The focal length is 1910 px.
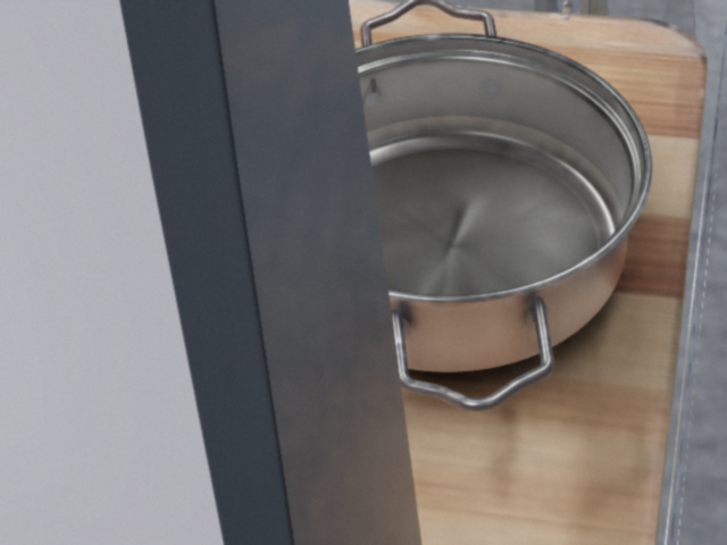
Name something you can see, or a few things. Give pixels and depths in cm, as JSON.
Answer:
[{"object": "silver metal pot", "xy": [467, 246], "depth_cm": 49.9}]

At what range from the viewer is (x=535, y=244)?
0.50 metres

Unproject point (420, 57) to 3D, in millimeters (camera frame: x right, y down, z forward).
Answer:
(15, -58, 514)

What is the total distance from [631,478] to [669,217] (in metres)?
0.09

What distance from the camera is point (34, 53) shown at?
260mm

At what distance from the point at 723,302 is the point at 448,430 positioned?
872 mm

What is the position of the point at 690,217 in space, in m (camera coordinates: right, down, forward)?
(0.086, -0.015, 0.505)

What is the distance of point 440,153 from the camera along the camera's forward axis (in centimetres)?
52.5

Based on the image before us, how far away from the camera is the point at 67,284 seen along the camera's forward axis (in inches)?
11.52

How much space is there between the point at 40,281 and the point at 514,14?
30.2 centimetres

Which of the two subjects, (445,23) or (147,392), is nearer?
(147,392)

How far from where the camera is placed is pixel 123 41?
10.04 inches

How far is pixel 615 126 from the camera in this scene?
490mm

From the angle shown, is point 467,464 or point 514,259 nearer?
point 467,464

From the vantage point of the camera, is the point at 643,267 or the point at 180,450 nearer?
the point at 180,450

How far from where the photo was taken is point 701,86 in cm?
54.2

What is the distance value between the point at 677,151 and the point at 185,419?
0.25 meters

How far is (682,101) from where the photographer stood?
53.8 centimetres
